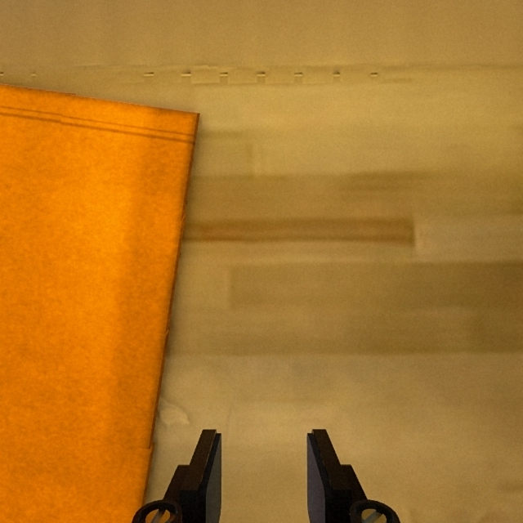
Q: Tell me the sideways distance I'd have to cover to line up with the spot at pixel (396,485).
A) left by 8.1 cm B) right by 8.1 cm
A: B
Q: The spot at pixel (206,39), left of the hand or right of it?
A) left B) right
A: A
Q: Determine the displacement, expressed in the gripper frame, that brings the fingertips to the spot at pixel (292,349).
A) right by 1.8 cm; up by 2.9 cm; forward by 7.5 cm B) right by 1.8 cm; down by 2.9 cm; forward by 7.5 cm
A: A
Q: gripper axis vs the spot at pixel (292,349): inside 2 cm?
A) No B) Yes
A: A
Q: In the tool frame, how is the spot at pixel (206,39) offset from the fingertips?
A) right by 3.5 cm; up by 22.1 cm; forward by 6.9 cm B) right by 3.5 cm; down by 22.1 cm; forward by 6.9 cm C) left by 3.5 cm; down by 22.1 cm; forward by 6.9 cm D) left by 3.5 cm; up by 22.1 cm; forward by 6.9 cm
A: D
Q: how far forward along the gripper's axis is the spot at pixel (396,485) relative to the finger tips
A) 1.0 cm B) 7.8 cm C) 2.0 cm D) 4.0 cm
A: B
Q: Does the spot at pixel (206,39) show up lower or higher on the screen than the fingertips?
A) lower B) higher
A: B
